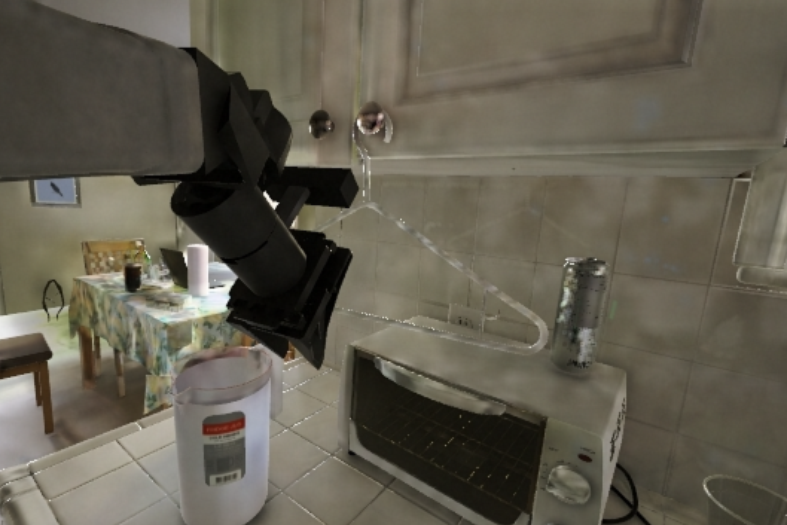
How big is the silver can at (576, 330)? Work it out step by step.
Actual span ≈ 16.6 cm
Edge pixels: (570, 373), (588, 257)
Span in the image = √((588 - 570)² + (373 - 257)²) = 117 px
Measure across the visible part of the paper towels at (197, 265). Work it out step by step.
Actual span ≈ 29.7 cm
Edge pixels: (197, 243), (197, 297)
Span in the image = 297 - 243 = 54 px
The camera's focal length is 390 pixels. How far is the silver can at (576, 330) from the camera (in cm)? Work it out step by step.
Distance from the camera = focal length · actual span / span in the image = 390 · 16.6 / 117 = 55.3 cm
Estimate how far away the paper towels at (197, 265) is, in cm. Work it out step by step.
Distance from the camera = focal length · actual span / span in the image = 390 · 29.7 / 54 = 214.5 cm
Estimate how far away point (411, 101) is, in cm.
43.1
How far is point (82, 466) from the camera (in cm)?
59.8
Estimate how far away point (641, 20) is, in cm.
29.8
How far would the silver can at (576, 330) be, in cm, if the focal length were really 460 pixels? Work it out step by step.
Distance from the camera = focal length · actual span / span in the image = 460 · 16.6 / 117 = 65.3 cm
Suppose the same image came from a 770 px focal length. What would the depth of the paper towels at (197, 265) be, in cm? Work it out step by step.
Distance from the camera = focal length · actual span / span in the image = 770 · 29.7 / 54 = 423.5 cm
